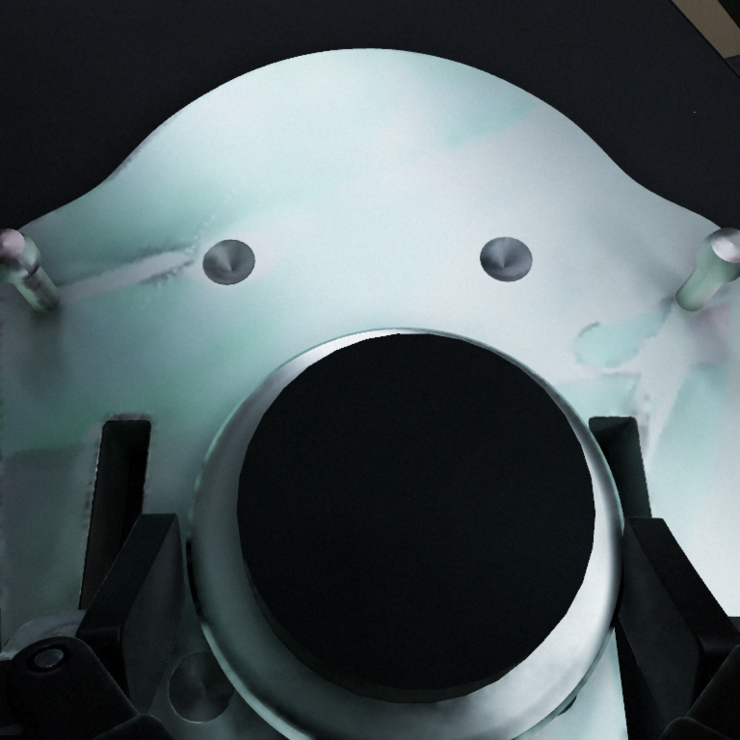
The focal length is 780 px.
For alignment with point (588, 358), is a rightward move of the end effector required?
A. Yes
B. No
A
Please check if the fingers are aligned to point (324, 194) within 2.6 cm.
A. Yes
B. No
B
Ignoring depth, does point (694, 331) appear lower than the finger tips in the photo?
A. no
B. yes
A
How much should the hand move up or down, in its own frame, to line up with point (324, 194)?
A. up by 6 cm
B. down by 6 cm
A
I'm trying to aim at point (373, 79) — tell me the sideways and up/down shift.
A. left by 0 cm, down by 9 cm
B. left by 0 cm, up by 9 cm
B
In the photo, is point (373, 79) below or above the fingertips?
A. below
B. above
B
